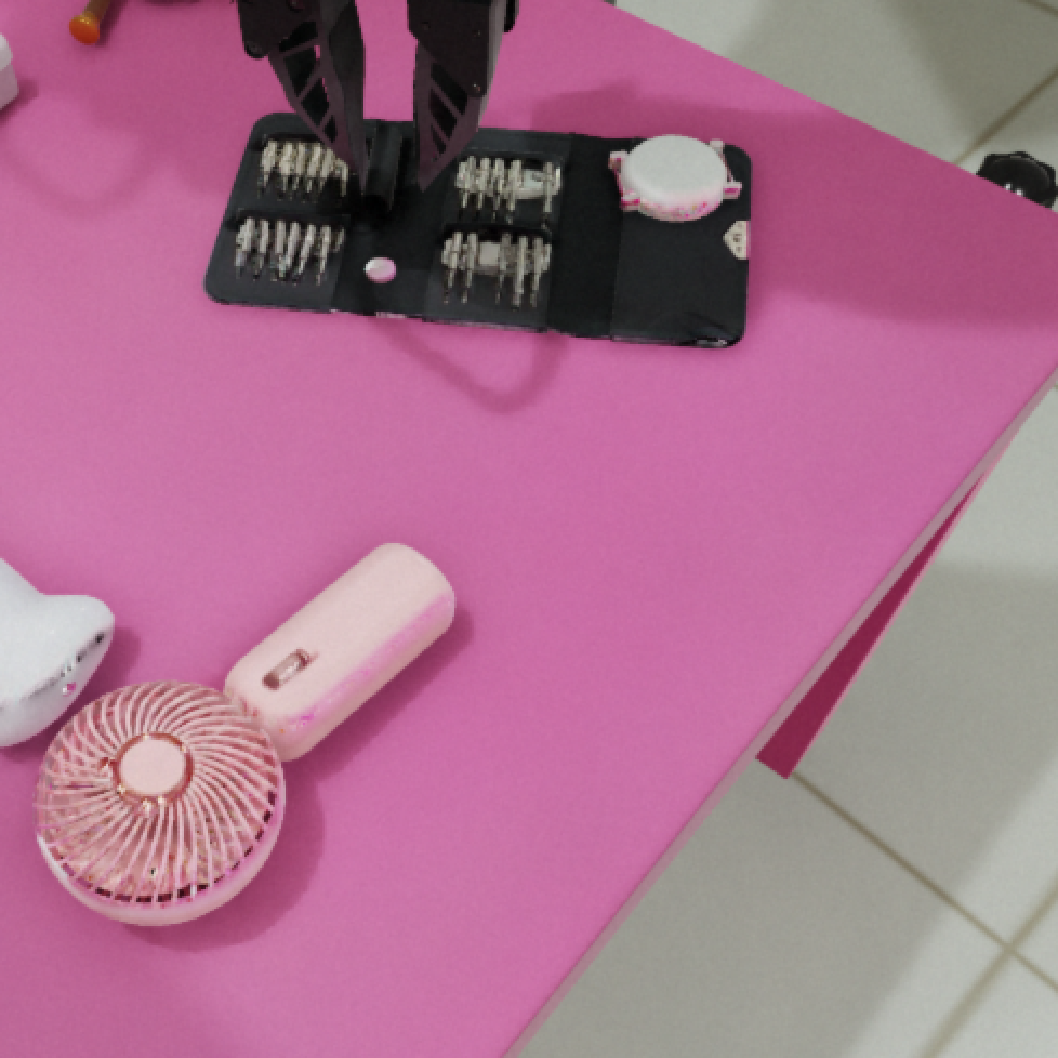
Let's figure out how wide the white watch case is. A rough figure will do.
I'd say 4 centimeters.
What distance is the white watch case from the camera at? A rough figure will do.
The white watch case sits about 49 centimeters away.
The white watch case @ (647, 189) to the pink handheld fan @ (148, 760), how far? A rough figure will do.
I get 30 centimeters.
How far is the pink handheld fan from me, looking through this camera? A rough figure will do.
Maybe 34 centimeters.
